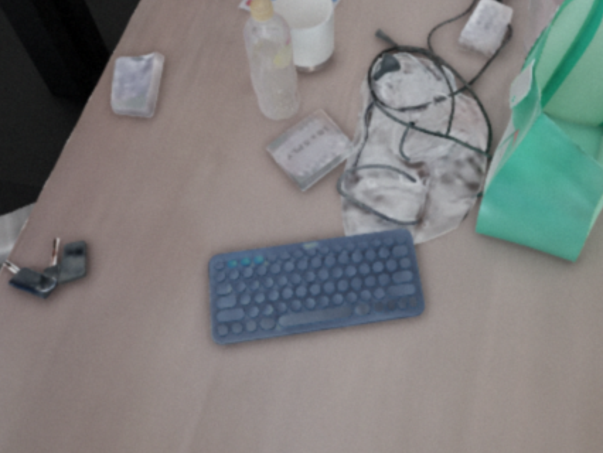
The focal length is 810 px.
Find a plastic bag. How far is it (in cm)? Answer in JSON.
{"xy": [443, 184], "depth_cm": 112.4}
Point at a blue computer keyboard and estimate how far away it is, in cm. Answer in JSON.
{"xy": [324, 300], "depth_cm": 104.4}
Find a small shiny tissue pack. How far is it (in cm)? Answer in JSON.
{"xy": [133, 98], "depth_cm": 122.2}
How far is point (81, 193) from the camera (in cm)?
115.2
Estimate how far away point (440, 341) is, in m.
1.024
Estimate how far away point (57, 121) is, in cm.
184.2
